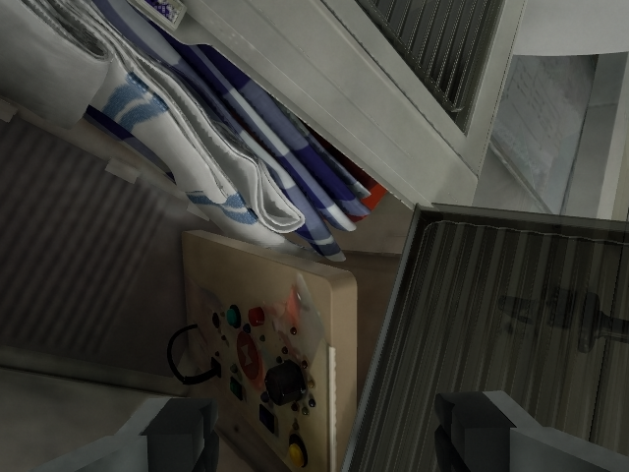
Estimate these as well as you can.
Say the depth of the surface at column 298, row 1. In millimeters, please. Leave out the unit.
168
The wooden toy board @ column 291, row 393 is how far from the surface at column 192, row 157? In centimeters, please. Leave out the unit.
15.5
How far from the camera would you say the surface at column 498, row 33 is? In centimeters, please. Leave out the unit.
28.7
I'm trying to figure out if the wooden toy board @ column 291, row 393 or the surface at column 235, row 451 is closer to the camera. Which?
wooden toy board @ column 291, row 393
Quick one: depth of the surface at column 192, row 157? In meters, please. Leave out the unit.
0.224
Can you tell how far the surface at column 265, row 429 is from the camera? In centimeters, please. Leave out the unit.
28.9
